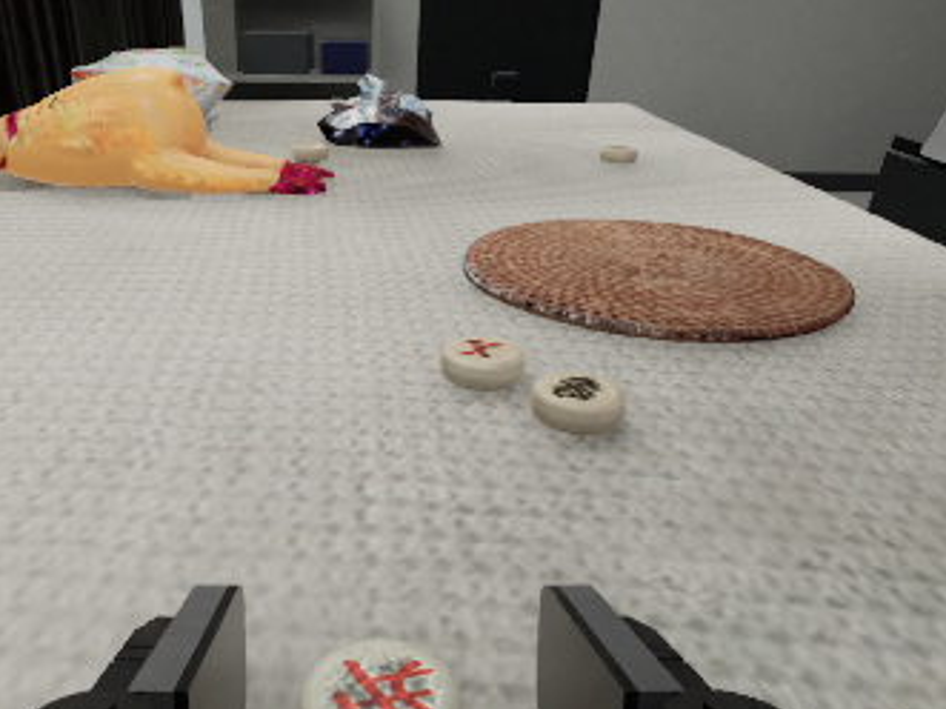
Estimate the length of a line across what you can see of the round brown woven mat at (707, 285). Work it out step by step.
Actual size ~ 15.2 cm
Edges: (463, 261), (854, 300)
Size in the image = sqrt((854 - 463)**2 + (300 - 261)**2) = 393 px
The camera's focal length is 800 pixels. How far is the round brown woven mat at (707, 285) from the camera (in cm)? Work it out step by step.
Depth = focal length * actual size / size in the image = 800 * 15.2 / 393 = 30.9 cm
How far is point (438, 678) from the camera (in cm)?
12.9
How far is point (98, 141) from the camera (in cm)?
45.4
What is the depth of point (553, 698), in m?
0.114
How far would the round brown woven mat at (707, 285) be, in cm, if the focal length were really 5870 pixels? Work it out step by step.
Depth = focal length * actual size / size in the image = 5870 * 15.2 / 393 = 227.0 cm
